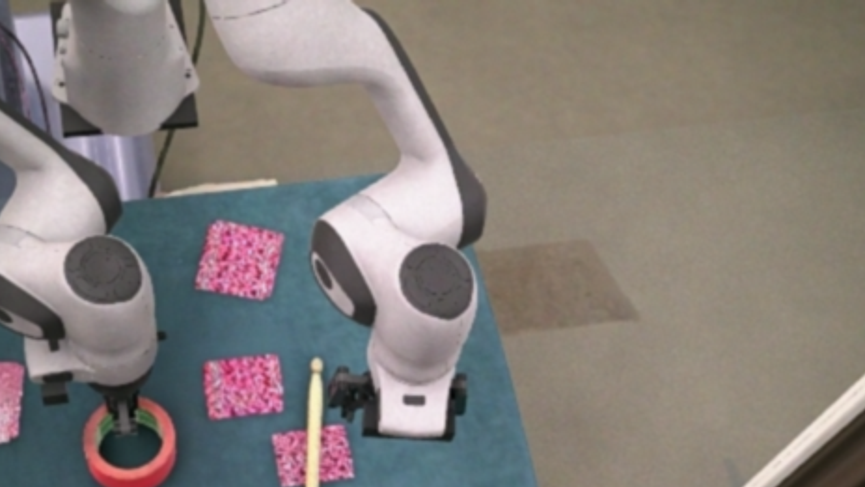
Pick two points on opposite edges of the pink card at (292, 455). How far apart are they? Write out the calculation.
True size ≈ 5.4 cm
Edges: (289, 433), (295, 477)
Apparent size = √((295 − 289)² + (477 − 433)²) = 44 px
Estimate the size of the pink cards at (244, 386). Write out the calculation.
True size ≈ 9.0 cm
Edges: (205, 391), (281, 382)
Apparent size = √((281 − 205)² + (391 − 382)²) = 77 px
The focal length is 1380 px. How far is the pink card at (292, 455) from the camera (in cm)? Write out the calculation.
Depth = focal length × true size / apparent size = 1380 × 5.4 / 44 = 169.4 cm
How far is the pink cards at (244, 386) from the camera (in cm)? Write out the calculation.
Depth = focal length × true size / apparent size = 1380 × 9.0 / 77 = 161.3 cm
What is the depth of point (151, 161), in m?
2.18
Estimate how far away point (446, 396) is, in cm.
133.4
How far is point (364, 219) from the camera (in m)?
1.27
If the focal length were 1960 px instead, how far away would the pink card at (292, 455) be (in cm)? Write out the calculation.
Depth = focal length × true size / apparent size = 1960 × 5.4 / 44 = 240.5 cm
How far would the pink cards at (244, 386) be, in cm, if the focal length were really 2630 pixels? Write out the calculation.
Depth = focal length × true size / apparent size = 2630 × 9.0 / 77 = 307.4 cm
